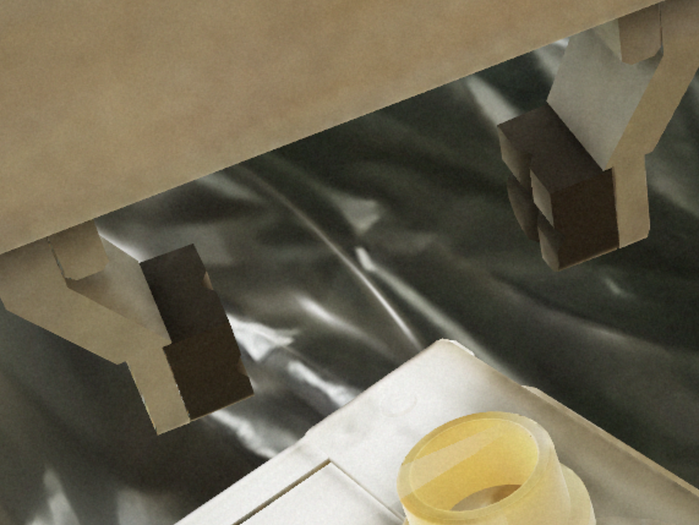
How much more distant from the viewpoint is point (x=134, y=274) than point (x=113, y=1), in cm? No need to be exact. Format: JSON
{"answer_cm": 5}
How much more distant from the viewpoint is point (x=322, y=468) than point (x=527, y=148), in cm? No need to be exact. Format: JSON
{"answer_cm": 9}
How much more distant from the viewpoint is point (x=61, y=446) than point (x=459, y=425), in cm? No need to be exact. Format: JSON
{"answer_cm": 62}
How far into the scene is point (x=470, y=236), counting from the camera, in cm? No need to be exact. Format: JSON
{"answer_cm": 90}
